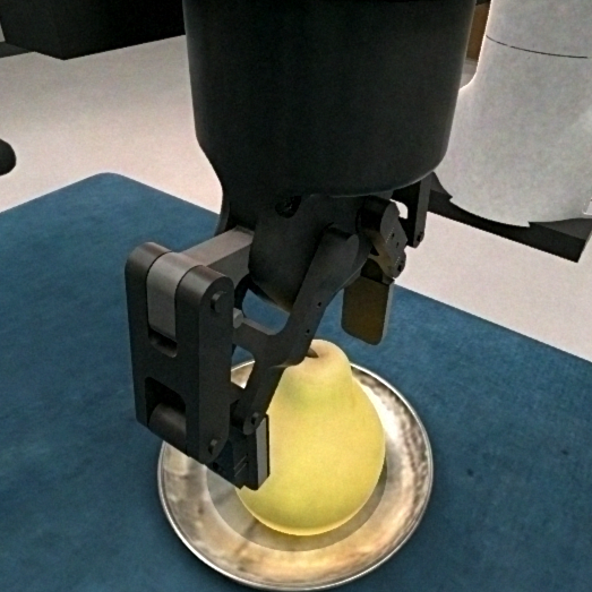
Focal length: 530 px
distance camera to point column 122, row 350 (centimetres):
35.2
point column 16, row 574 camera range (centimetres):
24.4
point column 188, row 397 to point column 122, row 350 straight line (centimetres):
23.0
